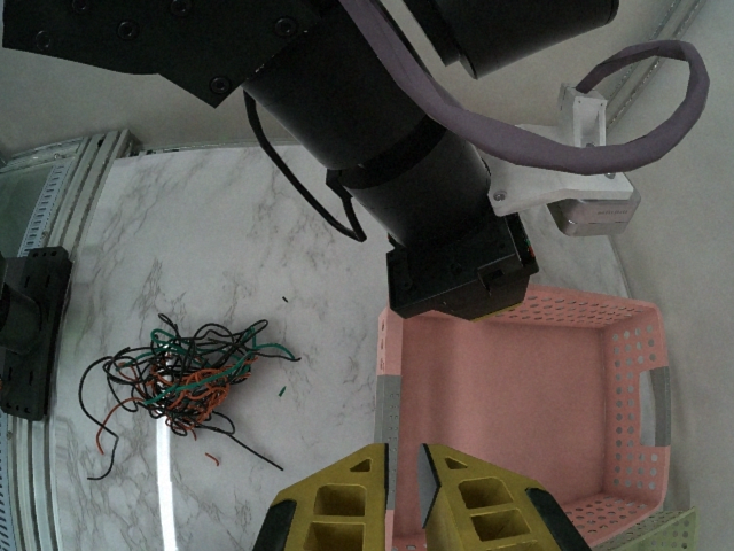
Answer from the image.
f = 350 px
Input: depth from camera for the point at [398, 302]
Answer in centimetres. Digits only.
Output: 15.7
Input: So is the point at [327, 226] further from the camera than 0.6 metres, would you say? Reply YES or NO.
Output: NO
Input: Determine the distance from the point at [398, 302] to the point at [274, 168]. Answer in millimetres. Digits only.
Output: 303
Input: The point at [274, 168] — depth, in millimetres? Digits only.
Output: 395
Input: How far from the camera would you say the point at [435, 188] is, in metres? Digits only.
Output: 0.127
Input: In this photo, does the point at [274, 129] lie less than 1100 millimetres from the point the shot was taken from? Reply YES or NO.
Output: YES
